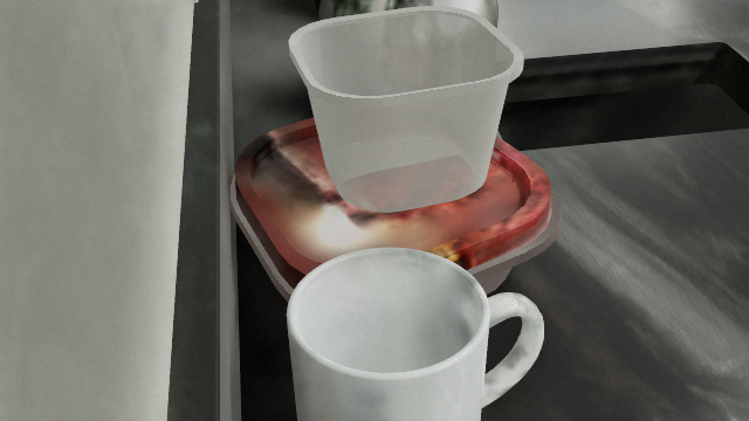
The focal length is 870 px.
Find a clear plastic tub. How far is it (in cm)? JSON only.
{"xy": [426, 131], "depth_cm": 42.8}
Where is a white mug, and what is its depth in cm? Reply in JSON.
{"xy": [349, 309], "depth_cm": 38.2}
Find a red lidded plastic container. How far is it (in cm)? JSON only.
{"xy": [495, 268], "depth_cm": 43.3}
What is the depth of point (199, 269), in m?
0.344
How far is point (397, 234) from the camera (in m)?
0.446
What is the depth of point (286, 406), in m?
0.418
